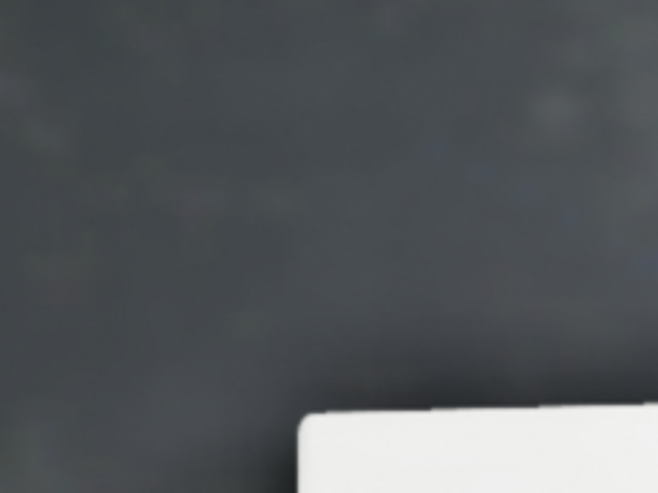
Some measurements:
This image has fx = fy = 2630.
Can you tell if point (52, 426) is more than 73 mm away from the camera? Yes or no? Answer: Yes
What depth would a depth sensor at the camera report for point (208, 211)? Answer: 99 mm
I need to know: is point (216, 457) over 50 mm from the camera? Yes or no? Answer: Yes
